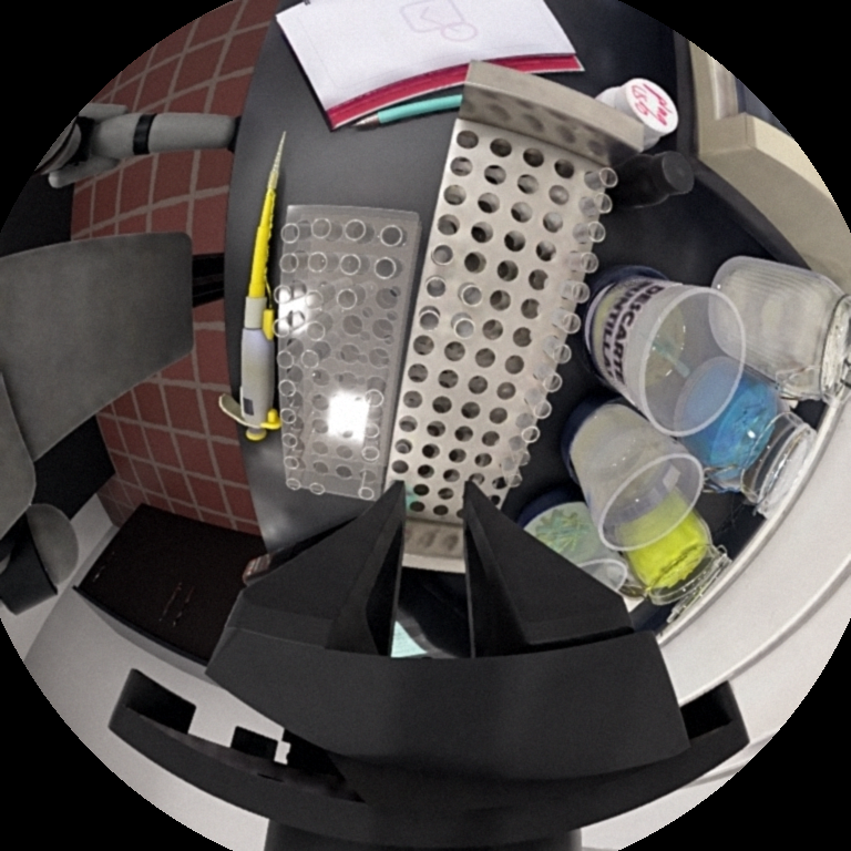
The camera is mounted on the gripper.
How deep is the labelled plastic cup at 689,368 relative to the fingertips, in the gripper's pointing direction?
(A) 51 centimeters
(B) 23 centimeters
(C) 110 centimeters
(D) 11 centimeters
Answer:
D
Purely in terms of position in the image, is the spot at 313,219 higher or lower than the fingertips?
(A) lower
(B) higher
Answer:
B
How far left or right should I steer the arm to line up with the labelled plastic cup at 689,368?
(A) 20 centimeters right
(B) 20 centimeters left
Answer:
A
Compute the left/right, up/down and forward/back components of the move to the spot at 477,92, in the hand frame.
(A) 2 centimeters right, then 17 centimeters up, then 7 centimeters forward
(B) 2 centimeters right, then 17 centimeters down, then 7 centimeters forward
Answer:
A
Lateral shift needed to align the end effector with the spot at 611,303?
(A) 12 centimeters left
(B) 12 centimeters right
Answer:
B
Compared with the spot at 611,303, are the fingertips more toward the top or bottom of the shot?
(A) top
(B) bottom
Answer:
B
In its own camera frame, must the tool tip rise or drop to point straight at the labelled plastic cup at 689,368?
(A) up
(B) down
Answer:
A
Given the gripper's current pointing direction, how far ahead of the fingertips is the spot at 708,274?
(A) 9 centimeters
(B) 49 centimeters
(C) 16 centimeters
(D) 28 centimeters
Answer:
C
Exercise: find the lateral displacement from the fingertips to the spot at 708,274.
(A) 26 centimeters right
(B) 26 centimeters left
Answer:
A
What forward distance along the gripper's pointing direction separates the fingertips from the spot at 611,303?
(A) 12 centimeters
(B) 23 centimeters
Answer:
A
